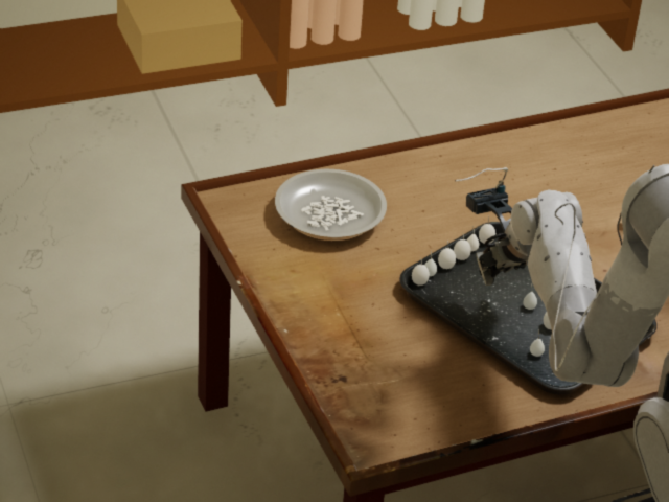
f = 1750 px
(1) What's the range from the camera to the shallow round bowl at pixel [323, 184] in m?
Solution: 3.37 m
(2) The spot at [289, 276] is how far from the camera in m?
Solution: 3.16 m
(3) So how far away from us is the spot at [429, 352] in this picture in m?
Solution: 3.02 m
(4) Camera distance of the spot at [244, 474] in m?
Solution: 3.51 m
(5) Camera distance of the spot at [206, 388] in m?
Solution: 3.60 m
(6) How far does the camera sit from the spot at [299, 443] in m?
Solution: 3.58 m
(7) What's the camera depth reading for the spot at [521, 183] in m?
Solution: 3.42 m
